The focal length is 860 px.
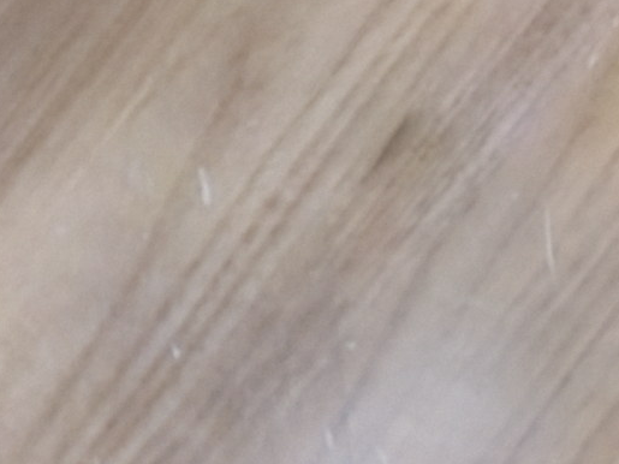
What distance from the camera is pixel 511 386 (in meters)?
0.219

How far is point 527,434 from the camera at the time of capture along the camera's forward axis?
21.9 cm

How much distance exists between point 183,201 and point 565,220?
98 mm

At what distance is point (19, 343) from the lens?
0.736 feet

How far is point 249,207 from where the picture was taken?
22.2 cm

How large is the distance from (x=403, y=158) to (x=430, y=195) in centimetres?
1.2

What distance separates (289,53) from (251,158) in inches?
1.12

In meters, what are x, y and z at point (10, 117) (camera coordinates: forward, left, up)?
(0.224, 0.077, 0.030)

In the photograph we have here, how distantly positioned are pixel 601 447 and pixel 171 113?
13.9cm

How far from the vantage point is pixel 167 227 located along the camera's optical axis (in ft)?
0.730

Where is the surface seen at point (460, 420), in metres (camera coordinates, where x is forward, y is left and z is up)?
(0.220, -0.039, -0.048)

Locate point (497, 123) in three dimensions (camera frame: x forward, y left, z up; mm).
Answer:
(219, -48, 28)

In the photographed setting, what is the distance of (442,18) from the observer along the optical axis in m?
0.219

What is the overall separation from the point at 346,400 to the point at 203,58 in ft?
0.312

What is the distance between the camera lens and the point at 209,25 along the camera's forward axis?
0.728ft

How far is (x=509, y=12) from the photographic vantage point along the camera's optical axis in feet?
0.717

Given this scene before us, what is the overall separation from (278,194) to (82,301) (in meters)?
0.058

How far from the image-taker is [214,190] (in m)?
0.222
